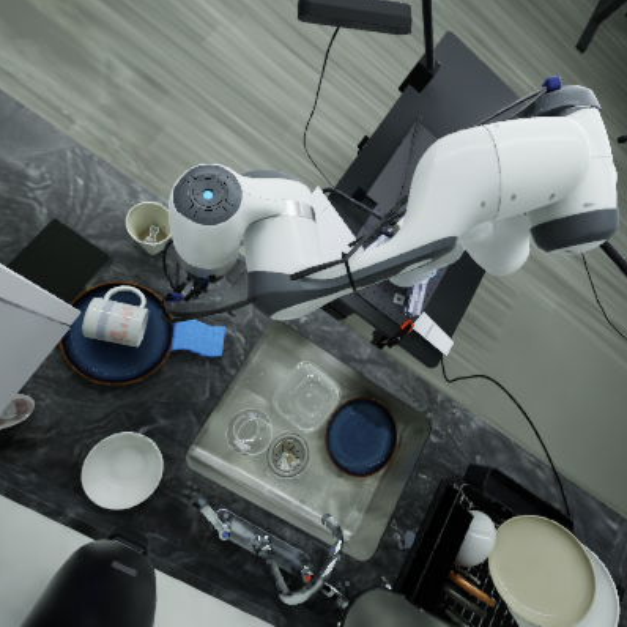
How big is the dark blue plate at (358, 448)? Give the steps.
Actual span ≈ 22.0 cm
Edges: (360, 396), (360, 477)
Span in the image = 477 - 396 = 81 px
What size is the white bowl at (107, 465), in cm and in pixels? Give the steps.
Actual span ≈ 14.5 cm
Edges: (96, 445), (148, 496)
Span in the image = √((148 - 96)² + (496 - 445)²) = 73 px
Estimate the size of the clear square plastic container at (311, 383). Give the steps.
Actual span ≈ 16.4 cm
Edges: (288, 420), (326, 373)
Span in the image = √((326 - 288)² + (420 - 373)²) = 60 px
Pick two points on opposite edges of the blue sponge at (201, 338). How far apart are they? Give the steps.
Actual span ≈ 10.9 cm
Edges: (173, 333), (223, 342)
Span in the image = √((223 - 173)² + (342 - 333)²) = 51 px
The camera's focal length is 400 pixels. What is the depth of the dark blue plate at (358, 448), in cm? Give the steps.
Depth = focal length × actual span / span in the image = 400 × 22.0 / 81 = 108.6 cm
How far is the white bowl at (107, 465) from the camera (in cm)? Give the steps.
Depth = focal length × actual span / span in the image = 400 × 14.5 / 73 = 79.5 cm
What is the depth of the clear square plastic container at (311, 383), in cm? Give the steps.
Depth = focal length × actual span / span in the image = 400 × 16.4 / 60 = 109.3 cm
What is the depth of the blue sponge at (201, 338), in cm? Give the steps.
Depth = focal length × actual span / span in the image = 400 × 10.9 / 51 = 85.5 cm
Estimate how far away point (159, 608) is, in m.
0.635
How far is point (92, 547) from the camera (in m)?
0.495
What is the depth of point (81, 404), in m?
0.827
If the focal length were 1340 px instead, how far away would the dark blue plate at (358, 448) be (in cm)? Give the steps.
Depth = focal length × actual span / span in the image = 1340 × 22.0 / 81 = 364.0 cm
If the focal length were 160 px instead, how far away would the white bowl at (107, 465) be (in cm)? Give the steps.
Depth = focal length × actual span / span in the image = 160 × 14.5 / 73 = 31.8 cm
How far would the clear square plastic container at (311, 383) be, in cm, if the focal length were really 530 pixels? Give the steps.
Depth = focal length × actual span / span in the image = 530 × 16.4 / 60 = 144.9 cm
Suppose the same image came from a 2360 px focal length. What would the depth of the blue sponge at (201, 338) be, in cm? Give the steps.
Depth = focal length × actual span / span in the image = 2360 × 10.9 / 51 = 504.4 cm
